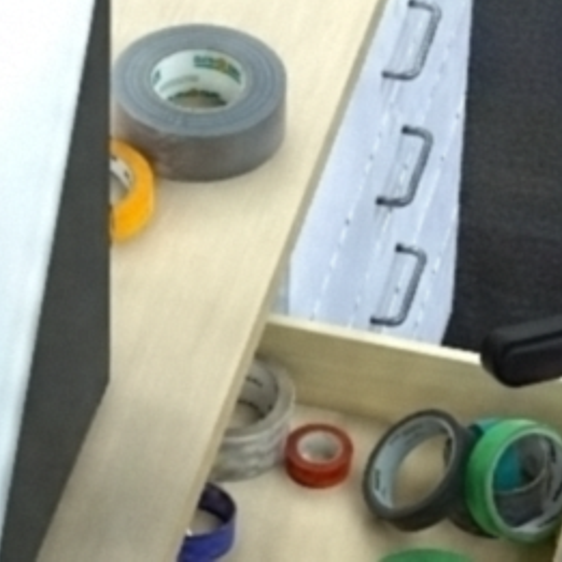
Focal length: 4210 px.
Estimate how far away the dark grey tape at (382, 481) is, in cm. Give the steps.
Real size: about 9.6 cm
Edges: (377, 515), (466, 426)
Apparent size = sqrt((466 - 377)^2 + (515 - 426)^2) = 126 px
Depth = focal length * real size / apparent size = 4210 * 9.6 / 126 = 320.8 cm
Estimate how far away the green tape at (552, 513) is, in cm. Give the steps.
Real size: about 9.0 cm
Edges: (505, 537), (534, 422)
Apparent size = sqrt((534 - 505)^2 + (537 - 422)^2) = 119 px
Depth = focal length * real size / apparent size = 4210 * 9.0 / 119 = 318.4 cm
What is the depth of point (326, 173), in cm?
340.5
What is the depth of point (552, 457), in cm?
323.7
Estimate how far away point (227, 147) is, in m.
3.286
